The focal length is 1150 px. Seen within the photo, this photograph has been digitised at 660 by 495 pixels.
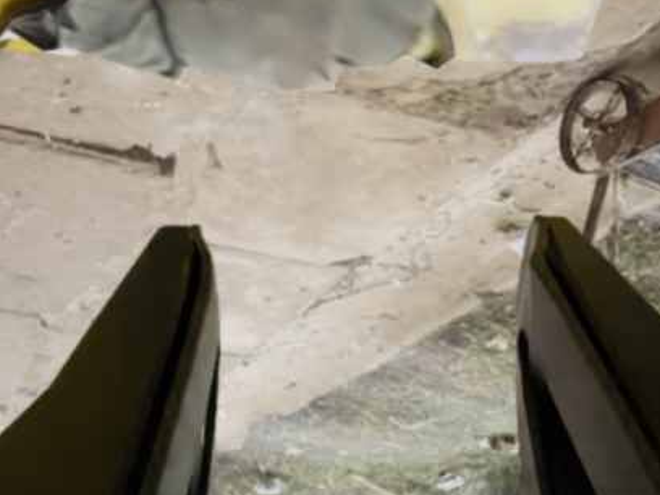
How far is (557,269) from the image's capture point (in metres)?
0.11

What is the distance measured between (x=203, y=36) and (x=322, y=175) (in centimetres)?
166.7

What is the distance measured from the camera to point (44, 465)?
7.8cm

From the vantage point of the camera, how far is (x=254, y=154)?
2018 millimetres

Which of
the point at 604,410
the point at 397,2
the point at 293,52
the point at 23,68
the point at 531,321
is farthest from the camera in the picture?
the point at 23,68

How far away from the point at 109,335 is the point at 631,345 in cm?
4.3

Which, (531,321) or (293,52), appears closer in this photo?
(531,321)

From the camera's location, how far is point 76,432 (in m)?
0.08

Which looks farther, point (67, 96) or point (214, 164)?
point (214, 164)

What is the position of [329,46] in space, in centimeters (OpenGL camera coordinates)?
(0.0, 7.5, -42.7)

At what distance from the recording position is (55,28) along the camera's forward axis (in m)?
0.42

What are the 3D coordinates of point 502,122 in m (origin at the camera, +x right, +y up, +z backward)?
(0.290, 0.211, -1.933)

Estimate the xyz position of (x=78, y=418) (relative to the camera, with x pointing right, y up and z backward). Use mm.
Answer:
(-18, -12, -84)

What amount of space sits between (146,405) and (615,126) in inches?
75.14

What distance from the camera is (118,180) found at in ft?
5.43

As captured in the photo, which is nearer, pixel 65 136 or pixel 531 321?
pixel 531 321

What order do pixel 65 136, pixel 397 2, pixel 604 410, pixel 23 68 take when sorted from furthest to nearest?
1. pixel 65 136
2. pixel 23 68
3. pixel 397 2
4. pixel 604 410

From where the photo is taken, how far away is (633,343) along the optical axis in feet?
0.30

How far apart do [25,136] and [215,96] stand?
0.29 m

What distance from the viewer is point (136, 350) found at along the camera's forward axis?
3.65 inches

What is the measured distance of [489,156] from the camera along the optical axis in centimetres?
203.3
